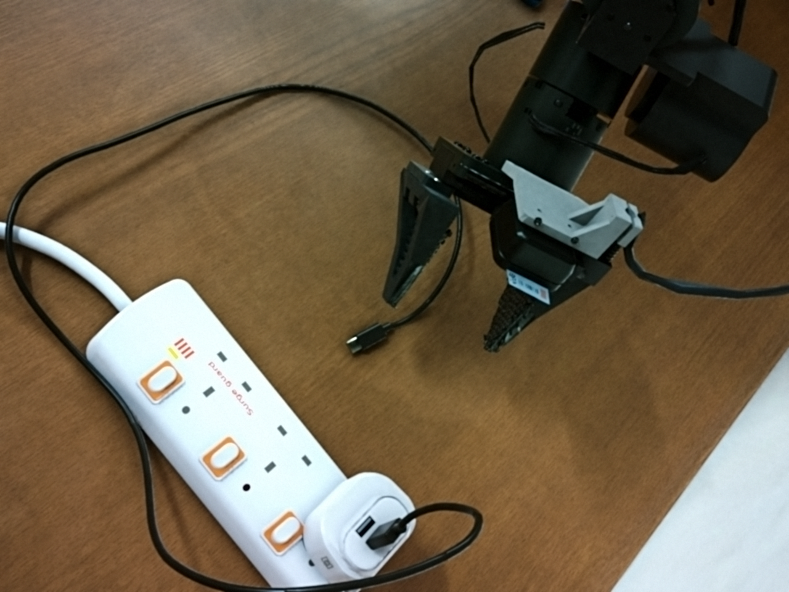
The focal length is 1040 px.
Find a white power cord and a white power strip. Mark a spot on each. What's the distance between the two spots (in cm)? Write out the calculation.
White power cord: pixel (44, 243), depth ≈ 57.9 cm
White power strip: pixel (261, 502), depth ≈ 57.2 cm
Gap in the image plane ≈ 18.7 cm
Depth gap = 57.9 − 57.2 = 0.7 cm
Straight-line distance = √(gap in the image plane² + depth gap²) = √(18.7² + 0.7²) = 18.7 cm
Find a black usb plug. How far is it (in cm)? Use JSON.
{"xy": [382, 535], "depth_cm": 53.8}
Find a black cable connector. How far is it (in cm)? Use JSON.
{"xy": [363, 338], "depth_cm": 66.8}
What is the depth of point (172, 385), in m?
0.57
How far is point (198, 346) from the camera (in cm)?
58.5
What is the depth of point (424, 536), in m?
0.64
